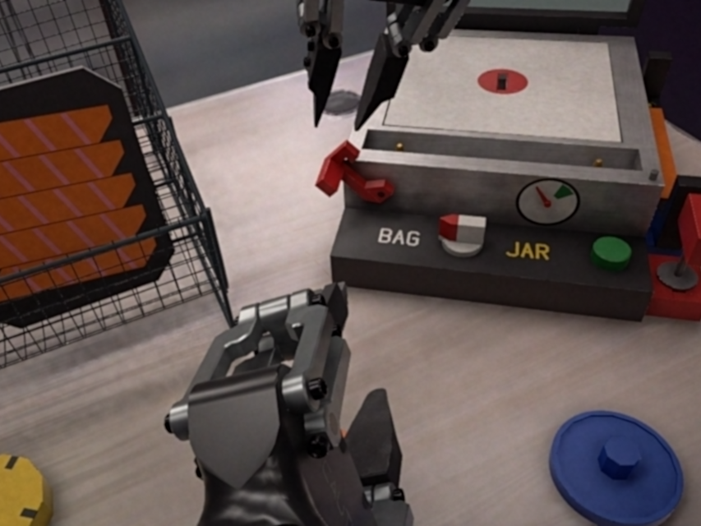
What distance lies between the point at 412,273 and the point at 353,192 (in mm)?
78

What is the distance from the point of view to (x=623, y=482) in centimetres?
37.8

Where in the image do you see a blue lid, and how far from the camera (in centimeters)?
[611,449], 37.3 centimeters

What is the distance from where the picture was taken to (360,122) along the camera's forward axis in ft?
1.256

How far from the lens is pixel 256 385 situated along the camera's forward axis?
0.156 metres

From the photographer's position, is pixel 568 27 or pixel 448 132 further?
pixel 568 27

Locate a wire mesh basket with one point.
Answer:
(214, 256)

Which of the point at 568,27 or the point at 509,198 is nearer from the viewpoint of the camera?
the point at 509,198

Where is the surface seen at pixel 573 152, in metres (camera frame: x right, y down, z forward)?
(0.160, -0.079, 0.488)

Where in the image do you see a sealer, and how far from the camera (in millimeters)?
(564, 237), 482 millimeters

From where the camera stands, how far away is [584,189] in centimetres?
46.0

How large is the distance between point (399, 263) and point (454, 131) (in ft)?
0.363

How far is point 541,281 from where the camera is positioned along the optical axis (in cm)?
45.5

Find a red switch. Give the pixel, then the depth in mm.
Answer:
(694, 255), 422 mm

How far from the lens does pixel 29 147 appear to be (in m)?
0.381

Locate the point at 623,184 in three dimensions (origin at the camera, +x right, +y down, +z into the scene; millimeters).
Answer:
(181, -52, 452)

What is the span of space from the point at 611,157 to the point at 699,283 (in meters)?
0.104

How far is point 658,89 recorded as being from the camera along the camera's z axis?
0.593 m

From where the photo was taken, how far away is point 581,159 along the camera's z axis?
1.610 feet

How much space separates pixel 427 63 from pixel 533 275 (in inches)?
8.66

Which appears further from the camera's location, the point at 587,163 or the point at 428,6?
the point at 587,163
